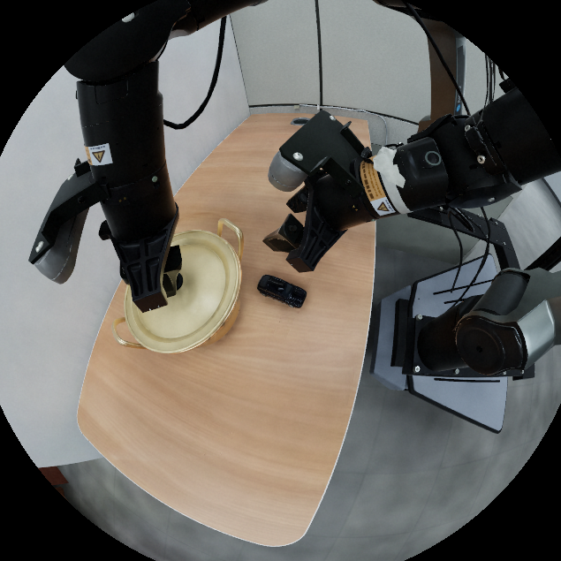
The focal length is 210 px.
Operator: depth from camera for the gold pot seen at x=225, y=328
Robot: 25.5 cm.
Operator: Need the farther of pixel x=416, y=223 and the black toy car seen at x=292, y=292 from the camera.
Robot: Pixel x=416, y=223.
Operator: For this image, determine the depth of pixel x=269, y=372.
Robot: 24.8 cm.
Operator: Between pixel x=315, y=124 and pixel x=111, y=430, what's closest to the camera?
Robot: Pixel x=315, y=124.
